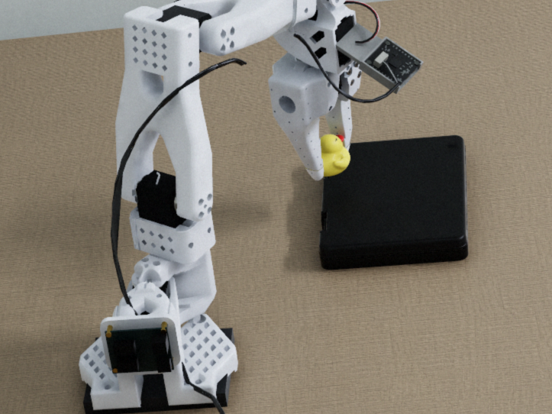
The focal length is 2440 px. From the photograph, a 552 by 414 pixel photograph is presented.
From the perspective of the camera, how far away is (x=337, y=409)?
167.2 cm

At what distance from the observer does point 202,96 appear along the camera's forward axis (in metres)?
2.066

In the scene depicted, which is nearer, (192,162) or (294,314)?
(192,162)

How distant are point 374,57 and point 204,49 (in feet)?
0.535

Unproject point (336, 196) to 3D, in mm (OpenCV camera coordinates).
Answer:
(46, -8, 1866)

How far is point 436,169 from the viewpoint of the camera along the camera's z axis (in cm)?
188.2

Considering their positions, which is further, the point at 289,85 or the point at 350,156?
the point at 350,156

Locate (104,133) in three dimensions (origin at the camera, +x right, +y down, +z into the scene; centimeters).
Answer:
(-14.3, -6.1, 203.4)

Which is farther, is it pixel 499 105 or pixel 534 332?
pixel 499 105

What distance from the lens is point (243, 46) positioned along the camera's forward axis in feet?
5.471

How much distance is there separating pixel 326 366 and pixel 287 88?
0.695ft

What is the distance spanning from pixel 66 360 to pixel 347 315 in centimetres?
20.6

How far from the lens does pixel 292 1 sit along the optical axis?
1.720 m

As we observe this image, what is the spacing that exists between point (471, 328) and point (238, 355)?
0.548 ft

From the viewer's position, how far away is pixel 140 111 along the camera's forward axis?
1.664 m

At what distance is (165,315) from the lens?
163.5cm

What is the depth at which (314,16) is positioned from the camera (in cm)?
177.0
